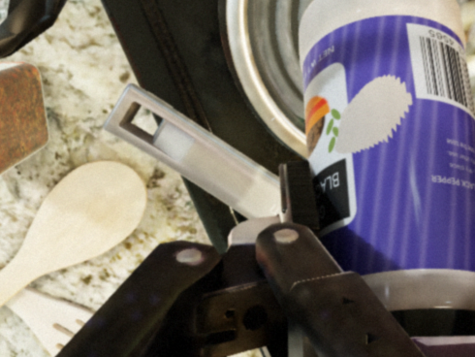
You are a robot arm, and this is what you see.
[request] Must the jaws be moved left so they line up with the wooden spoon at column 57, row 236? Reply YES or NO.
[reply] YES.
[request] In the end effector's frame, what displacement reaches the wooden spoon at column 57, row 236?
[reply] 7.1 inches to the left, 5.7 inches down, 9.4 inches forward.
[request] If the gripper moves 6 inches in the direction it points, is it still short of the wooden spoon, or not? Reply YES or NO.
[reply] YES.
